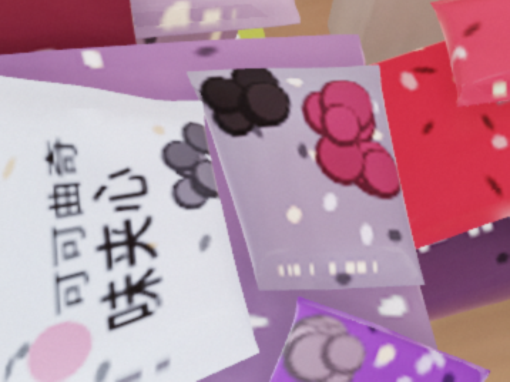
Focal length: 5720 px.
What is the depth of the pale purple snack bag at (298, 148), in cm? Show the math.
Actual size ≈ 9.9 cm
Edge pixels: (282, 68), (328, 289)
Apparent size = sqrt((328 - 282)^2 + (289 - 68)^2) = 226 px
Depth = focal length * actual size / apparent size = 5720 * 9.9 / 226 = 250.6 cm
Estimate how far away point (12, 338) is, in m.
2.33
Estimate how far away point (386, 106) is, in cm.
246.3
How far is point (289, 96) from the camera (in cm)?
237.9
